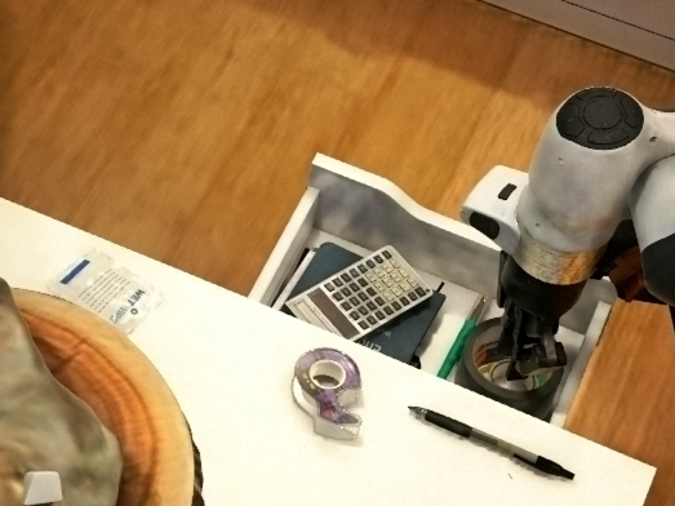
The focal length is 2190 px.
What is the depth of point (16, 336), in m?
1.605
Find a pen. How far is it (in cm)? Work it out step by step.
Position in the image: (547, 467)
Endpoints: (408, 406), (573, 477)
Apparent span = sqrt((573 - 408)^2 + (477 - 406)^2) = 180 px
Physical span ≈ 14.4 cm
Depth = focal length * physical span / apparent span = 2190 * 14.4 / 180 = 175.2 cm
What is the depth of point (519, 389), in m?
2.116
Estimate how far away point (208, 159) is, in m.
2.885
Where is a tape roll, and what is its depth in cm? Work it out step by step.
Position in the image: (310, 396)
Endpoints: (327, 347), (327, 438)
Apparent span = 438 - 347 = 91 px
Physical span ≈ 7.6 cm
Depth = focal length * physical span / apparent span = 2190 * 7.6 / 91 = 182.9 cm
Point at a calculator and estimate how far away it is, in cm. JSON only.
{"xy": [399, 288], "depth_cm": 211.7}
